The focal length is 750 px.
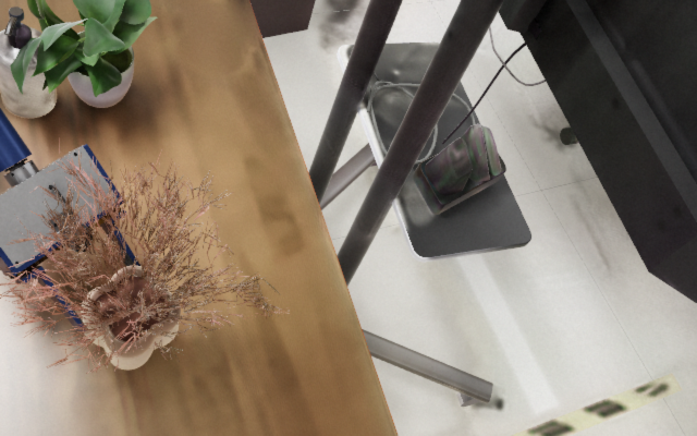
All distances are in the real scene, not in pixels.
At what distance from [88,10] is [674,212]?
0.790 m

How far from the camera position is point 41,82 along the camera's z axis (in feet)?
3.412

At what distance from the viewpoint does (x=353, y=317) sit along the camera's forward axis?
1.048 metres

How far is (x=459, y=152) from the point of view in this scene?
1.294 meters

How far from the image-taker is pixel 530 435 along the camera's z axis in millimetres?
1838

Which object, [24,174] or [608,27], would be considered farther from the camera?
[608,27]

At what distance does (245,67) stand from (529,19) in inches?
18.53

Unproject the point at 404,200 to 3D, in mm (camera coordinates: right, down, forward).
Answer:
(99, -32, 1336)

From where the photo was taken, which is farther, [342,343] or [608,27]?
[342,343]

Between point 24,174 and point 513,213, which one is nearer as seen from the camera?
point 24,174

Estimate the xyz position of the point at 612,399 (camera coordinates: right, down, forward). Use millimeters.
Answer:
(682, 468, 1947)

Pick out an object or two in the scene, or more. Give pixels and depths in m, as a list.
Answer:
- potted green plant [86, 64]: 1.008 m

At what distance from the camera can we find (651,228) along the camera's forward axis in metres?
0.877

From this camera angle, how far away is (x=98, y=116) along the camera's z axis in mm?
1121

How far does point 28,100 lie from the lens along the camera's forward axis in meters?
1.056

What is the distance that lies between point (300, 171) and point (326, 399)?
1.176 feet

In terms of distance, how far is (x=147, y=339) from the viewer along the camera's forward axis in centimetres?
86.2

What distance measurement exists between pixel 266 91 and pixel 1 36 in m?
0.397
